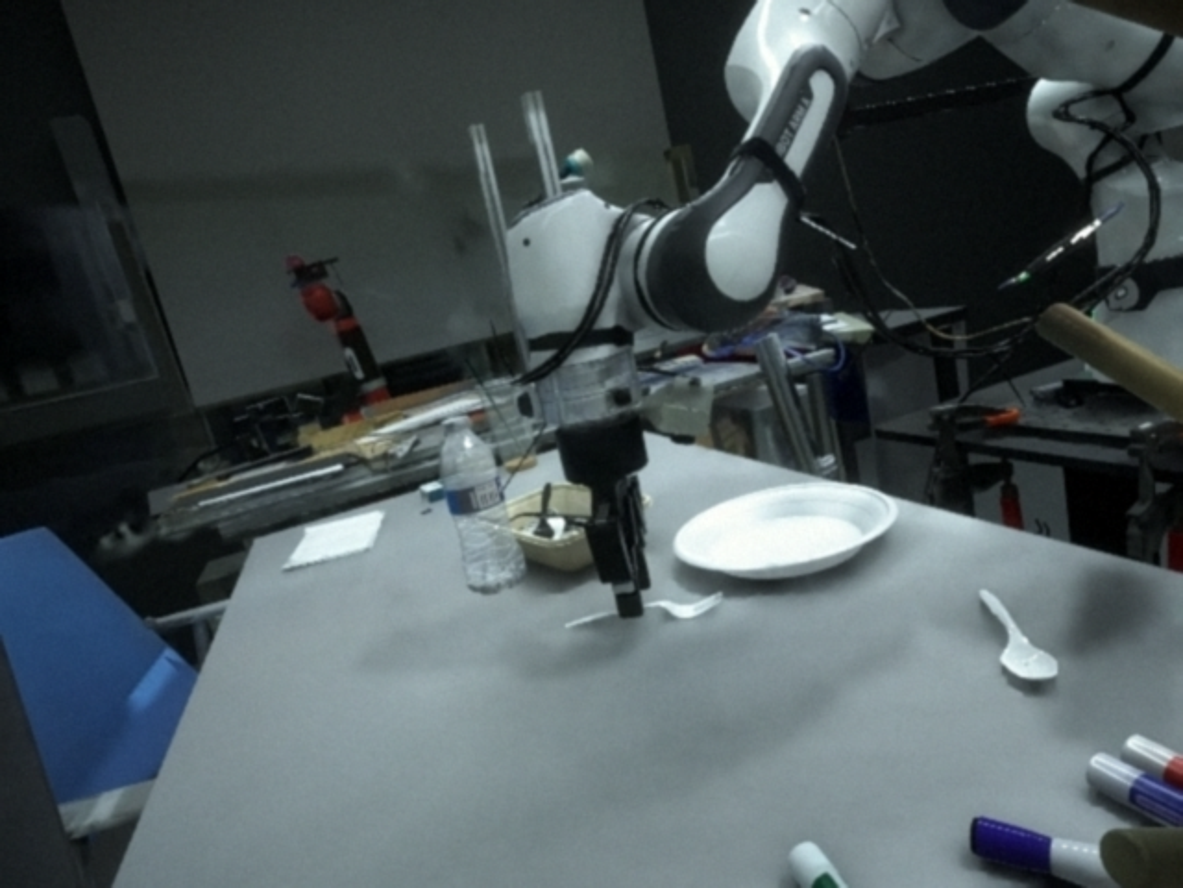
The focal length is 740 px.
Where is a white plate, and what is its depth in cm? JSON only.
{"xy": [736, 528], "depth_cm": 83.1}
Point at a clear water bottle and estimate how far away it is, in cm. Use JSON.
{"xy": [487, 509], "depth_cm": 78.8}
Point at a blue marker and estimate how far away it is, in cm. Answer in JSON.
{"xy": [1161, 801], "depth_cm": 33.9}
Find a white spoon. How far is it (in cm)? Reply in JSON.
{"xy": [1021, 648], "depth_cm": 49.5}
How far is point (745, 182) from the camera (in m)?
0.537
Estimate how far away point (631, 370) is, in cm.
60.6
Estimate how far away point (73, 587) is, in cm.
107.9
